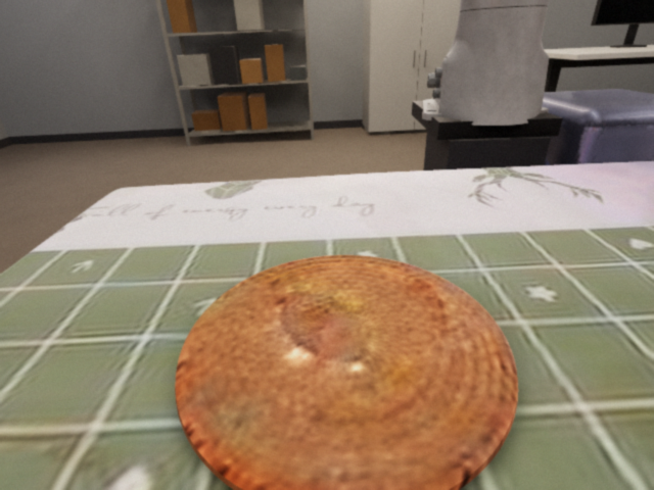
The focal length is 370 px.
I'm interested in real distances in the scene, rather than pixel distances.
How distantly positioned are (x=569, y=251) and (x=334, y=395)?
19.7 cm

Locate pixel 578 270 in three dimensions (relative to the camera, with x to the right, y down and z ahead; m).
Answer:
(0.156, 0.016, 0.230)

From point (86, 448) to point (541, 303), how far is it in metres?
0.222

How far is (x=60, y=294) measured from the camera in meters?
0.227

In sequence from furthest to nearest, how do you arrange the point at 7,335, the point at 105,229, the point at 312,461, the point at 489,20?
1. the point at 489,20
2. the point at 105,229
3. the point at 7,335
4. the point at 312,461

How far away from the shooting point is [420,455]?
0.126 metres

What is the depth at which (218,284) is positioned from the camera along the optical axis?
231 millimetres

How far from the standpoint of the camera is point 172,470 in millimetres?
131

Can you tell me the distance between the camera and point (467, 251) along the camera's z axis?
0.833ft

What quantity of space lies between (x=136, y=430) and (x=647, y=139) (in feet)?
2.354

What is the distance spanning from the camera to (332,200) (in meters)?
0.343

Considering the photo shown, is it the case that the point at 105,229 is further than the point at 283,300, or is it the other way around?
the point at 105,229

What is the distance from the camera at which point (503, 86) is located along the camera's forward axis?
495 millimetres

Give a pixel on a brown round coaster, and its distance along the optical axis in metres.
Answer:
[415, 418], 0.139 metres

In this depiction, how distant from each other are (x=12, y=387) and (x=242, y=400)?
0.355ft

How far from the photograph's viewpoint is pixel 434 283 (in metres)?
0.214

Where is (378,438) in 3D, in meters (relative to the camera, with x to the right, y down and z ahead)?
(0.018, 0.069, 0.132)

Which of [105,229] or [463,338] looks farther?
[105,229]
